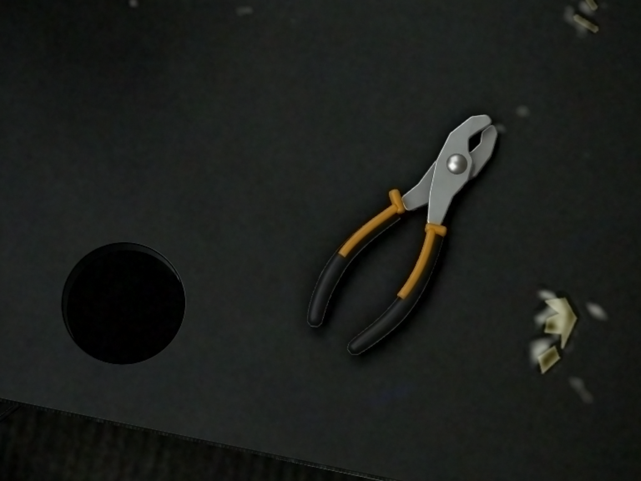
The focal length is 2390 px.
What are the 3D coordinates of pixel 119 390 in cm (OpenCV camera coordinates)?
(-10.9, 8.1, 129.6)

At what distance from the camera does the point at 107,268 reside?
4.613 feet

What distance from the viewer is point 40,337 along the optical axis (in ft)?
4.268

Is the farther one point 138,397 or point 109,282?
point 109,282

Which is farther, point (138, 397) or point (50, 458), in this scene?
point (50, 458)

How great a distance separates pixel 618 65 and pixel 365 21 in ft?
0.467

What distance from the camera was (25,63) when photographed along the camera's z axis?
1328 mm

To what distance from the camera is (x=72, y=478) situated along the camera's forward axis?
201.1 centimetres

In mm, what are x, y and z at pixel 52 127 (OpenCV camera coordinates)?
(-148, -63, 1321)

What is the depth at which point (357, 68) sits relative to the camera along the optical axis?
132.7cm

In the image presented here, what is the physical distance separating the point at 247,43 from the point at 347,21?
5.7cm

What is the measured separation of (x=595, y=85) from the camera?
4.350ft

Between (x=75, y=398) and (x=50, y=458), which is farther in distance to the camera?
(x=50, y=458)

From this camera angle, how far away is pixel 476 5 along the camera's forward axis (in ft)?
4.376

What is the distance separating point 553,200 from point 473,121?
62mm

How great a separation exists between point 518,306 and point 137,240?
212 mm

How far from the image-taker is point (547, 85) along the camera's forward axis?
1.326 meters

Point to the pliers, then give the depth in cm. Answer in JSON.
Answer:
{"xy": [444, 181], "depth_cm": 130.7}
